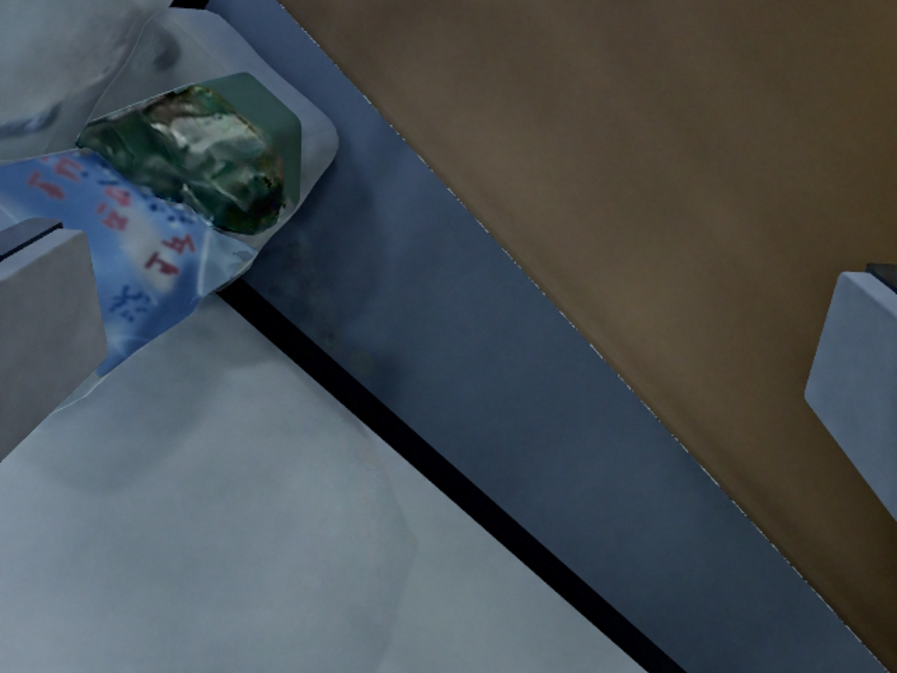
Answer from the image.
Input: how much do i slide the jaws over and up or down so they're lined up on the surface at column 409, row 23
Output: left by 0.6 inches; up by 1.1 inches
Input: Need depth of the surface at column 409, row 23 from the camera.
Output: 6.6 inches
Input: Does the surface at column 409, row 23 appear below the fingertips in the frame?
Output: no
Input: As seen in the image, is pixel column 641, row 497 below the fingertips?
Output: yes
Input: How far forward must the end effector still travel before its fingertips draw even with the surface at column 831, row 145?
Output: 3.3 inches
